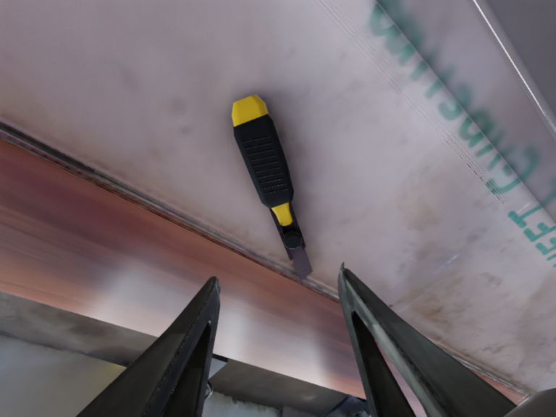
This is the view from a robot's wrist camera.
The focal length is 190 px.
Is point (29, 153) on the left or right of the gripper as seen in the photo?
That's left.

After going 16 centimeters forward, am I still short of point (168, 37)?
No.

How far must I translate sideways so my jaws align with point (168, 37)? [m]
Estimate: 0.073 meters to the left.

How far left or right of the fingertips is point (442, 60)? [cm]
Around 12.2 centimeters to the right.

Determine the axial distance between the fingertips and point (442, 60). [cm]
Approximately 10.3 centimeters.

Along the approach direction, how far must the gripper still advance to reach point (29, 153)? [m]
Point (29, 153): 0.092 meters.

